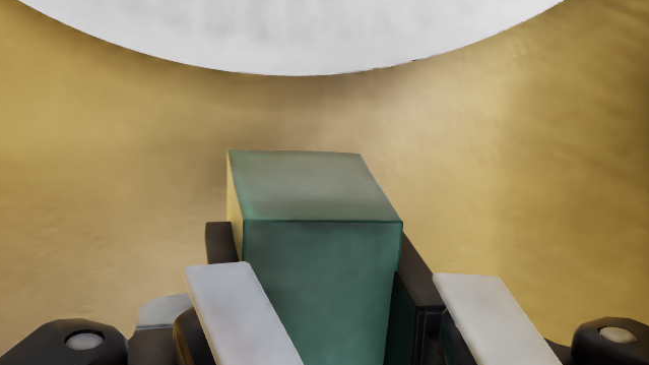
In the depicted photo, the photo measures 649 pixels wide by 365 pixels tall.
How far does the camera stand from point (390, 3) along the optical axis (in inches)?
7.66

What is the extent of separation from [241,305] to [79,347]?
0.074ft

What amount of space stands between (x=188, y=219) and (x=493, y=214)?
0.260 feet

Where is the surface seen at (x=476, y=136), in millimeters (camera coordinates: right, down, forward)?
(38, -11, 226)

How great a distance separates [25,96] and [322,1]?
0.239ft

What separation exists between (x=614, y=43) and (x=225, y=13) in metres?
0.099

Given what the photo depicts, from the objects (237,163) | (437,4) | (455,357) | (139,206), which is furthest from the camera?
(139,206)

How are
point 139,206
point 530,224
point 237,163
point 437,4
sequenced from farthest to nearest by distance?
point 530,224 > point 139,206 > point 437,4 > point 237,163

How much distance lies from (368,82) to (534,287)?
0.246ft

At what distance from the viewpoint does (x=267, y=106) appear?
21.4cm

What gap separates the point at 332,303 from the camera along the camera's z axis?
0.151 meters

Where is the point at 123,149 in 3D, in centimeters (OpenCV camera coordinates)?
(-4.9, -0.8, 21.1)

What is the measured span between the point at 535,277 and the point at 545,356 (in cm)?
14.0

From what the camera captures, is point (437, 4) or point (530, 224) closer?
point (437, 4)

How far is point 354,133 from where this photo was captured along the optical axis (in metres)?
0.220

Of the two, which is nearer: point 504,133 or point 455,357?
point 455,357

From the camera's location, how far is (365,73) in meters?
0.216

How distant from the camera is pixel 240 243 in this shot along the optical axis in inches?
5.83

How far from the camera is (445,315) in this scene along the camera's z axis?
0.436 ft

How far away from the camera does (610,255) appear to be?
0.245m

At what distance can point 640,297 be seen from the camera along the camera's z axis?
0.251 m

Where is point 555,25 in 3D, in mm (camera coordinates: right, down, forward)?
(55, -38, 220)
